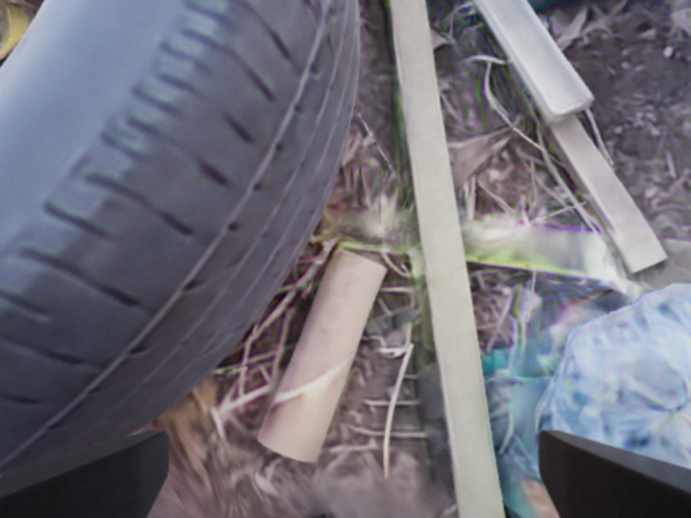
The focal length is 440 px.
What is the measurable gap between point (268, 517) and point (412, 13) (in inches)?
14.64

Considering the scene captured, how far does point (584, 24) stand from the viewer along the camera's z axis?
1.088 ft

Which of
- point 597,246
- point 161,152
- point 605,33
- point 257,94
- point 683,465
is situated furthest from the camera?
point 605,33

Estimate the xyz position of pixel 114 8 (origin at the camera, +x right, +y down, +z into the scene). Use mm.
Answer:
(-81, -88, 154)

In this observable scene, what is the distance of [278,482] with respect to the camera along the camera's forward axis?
0.283m

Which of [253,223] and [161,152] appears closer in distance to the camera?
[161,152]

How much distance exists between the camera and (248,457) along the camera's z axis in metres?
0.291

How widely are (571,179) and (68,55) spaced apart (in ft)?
0.983

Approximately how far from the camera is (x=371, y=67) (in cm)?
36.0

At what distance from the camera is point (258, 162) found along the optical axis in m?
0.187

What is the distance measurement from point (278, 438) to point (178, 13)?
0.725 feet

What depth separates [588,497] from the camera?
81mm

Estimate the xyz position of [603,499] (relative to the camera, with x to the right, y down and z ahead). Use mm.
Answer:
(46, 42, 77)

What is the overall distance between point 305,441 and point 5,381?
15.9cm

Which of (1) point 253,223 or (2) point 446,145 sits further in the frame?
(2) point 446,145

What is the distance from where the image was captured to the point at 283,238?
0.238 metres

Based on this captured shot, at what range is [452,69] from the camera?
33.9 cm
